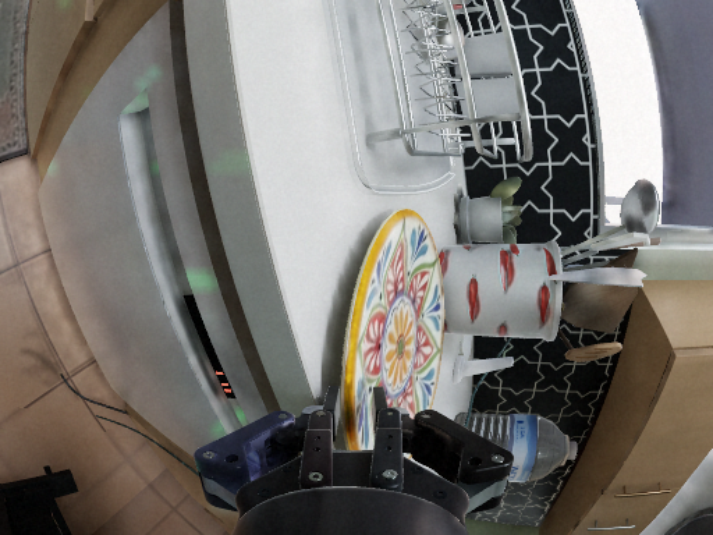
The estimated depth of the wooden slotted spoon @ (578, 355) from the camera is 0.34 m.
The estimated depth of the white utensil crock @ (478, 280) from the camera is 0.39 m.
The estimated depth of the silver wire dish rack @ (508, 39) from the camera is 0.15 m.
